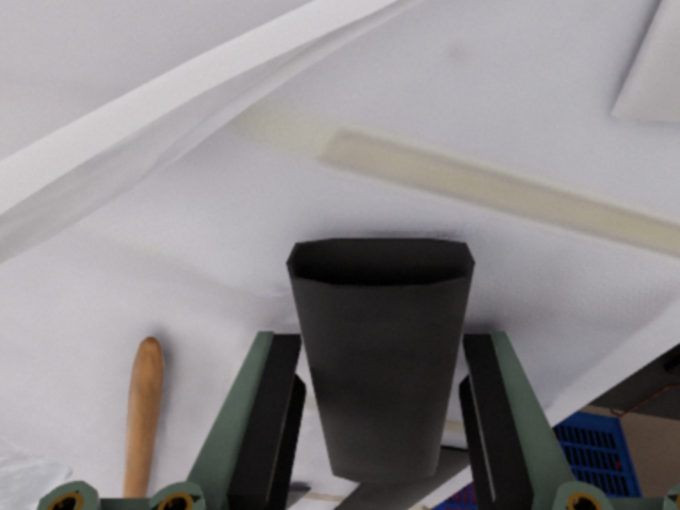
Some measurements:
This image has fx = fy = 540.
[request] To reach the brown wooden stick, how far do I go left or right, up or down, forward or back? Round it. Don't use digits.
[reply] left three inches, down two inches, forward one inch
